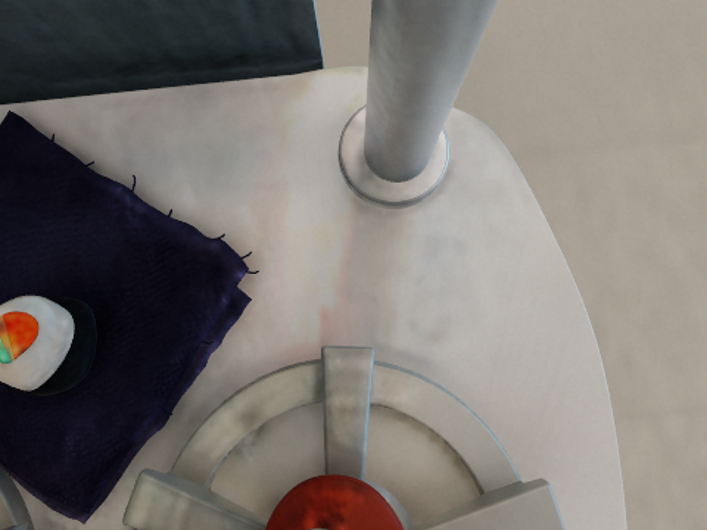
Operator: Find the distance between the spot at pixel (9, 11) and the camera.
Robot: 18.5 centimetres
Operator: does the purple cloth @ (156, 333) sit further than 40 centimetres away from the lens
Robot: Nope
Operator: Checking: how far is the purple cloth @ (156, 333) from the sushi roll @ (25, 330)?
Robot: 4.3 centimetres
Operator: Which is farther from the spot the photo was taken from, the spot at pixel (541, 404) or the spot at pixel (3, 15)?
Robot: The spot at pixel (541, 404)
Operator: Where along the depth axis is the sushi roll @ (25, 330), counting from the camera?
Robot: 19.2 centimetres
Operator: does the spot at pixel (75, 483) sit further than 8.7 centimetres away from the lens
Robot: Yep
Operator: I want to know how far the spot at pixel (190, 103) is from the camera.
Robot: 23.6 centimetres
